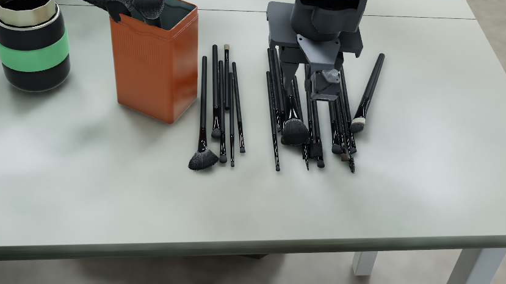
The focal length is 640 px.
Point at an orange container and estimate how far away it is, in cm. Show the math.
Pixel: (155, 84)
Endpoints: (112, 55), (197, 55)
Size in the image = 197 - 112 = 85 px
True size: about 9.9 cm
Distance = focal length * true size / size in the image = 640 * 9.9 / 85 = 74.5 cm
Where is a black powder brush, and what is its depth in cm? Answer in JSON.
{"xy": [295, 124], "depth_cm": 79.6}
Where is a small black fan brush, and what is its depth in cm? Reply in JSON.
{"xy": [199, 160], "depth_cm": 74.9}
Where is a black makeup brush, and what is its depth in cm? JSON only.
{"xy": [276, 65], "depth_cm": 89.6}
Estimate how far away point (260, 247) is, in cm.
68.9
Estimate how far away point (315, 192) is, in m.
0.740
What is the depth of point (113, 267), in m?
1.468
